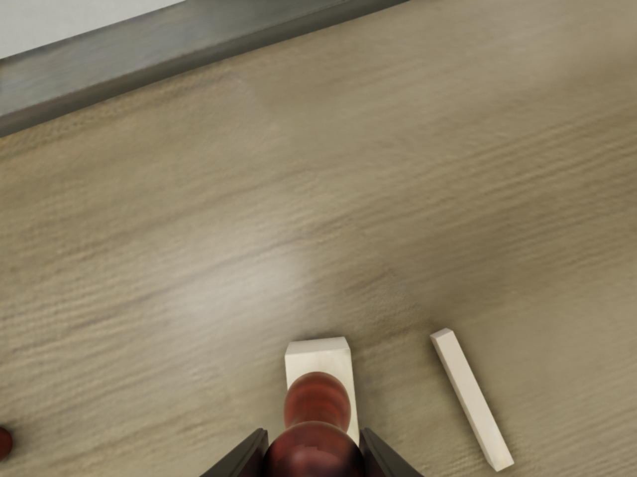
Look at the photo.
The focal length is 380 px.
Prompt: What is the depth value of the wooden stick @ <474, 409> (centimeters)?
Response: 18.1 cm

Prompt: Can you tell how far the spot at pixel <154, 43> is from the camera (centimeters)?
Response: 20.5 cm

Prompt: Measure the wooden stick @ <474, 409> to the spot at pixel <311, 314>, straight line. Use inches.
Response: 3.6 in

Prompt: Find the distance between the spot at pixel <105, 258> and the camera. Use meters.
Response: 0.195 m

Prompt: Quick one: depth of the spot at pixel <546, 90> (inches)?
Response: 8.1 in

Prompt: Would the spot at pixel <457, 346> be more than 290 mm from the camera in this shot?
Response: nope

